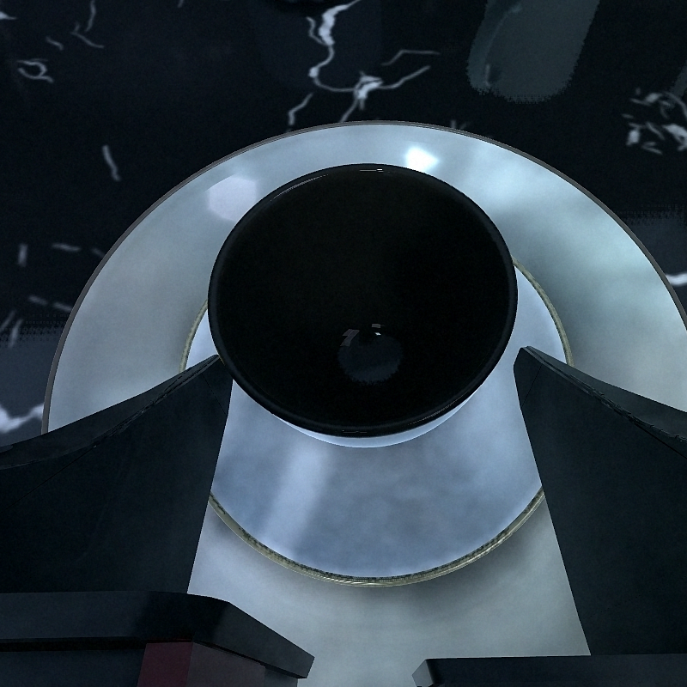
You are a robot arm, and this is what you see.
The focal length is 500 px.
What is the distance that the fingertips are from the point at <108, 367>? 10.8 cm
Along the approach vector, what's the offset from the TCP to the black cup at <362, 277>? 4.0 cm
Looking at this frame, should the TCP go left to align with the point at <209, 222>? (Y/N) Y
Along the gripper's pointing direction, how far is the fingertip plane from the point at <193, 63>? 26.7 cm
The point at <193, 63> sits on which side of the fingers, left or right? left
